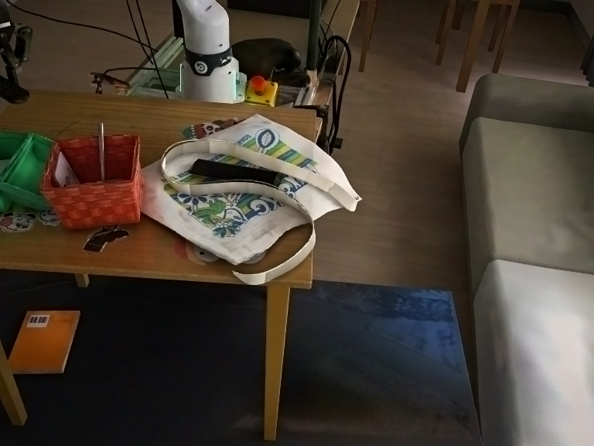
**Is the spot at pixel (151, 65) less than 2 feet out from the lens?**
No.

**am i right that the orange book at (43, 354) is further from camera than the red basket at (77, 211)**
Yes.

**Say how far the spot at pixel (65, 304) is from the red basket at (77, 211). Measure in feet.**
2.3 feet.

